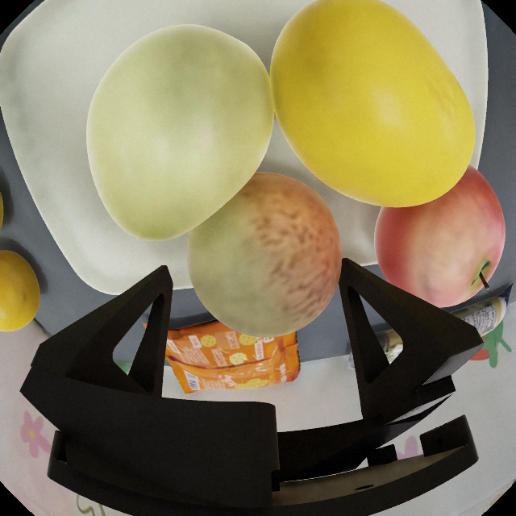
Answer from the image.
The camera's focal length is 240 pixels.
**Question:** What is the lateral distance, with direction, from the gripper tips to point (272, 363)?
**Answer:** Should be 0.018 meters right.

**Question:** What distance is point (181, 259) from the robot's fingertips?
**Answer:** That's about 0.069 meters.

**Question:** can u tell if point (193, 355) is left or right of gripper
**Answer:** Confirmed: left.

**Question:** Looking down the gripper's axis, how far ahead of the tips is point (272, 363)?
**Answer:** About 0.017 meters, forward only.

